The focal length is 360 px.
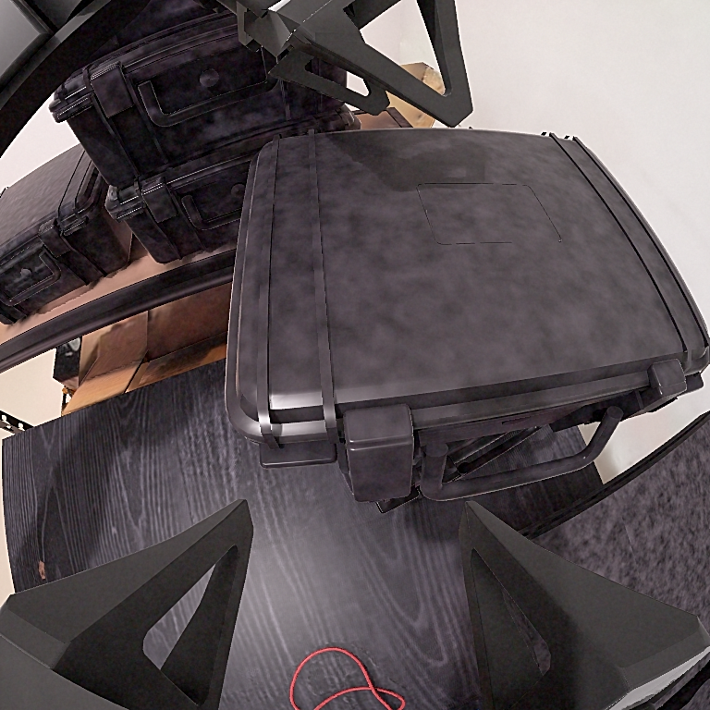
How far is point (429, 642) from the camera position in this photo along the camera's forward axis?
0.890 feet

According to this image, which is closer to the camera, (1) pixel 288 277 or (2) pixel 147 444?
(1) pixel 288 277

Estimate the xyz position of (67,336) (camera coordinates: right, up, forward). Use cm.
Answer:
(-36.2, 2.4, 35.5)

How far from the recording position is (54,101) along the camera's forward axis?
164 millimetres

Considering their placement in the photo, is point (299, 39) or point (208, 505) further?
point (208, 505)

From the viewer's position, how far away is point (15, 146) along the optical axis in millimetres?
884

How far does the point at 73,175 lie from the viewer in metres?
0.303

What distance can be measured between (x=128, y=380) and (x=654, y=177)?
1.013 meters

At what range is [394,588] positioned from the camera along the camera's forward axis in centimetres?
29.9

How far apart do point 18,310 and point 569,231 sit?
0.597 m

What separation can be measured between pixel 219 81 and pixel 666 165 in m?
0.759

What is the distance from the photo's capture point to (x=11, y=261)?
0.276 m

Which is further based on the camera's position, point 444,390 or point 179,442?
point 179,442

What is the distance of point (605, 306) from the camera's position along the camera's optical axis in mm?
145

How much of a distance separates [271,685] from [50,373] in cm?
170.9

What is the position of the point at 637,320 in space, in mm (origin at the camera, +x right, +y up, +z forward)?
(140, 17, 141)

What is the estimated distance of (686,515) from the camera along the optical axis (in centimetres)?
16.0

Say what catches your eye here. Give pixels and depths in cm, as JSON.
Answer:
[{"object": "black hard carrying case", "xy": [466, 300], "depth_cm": 14.7}]
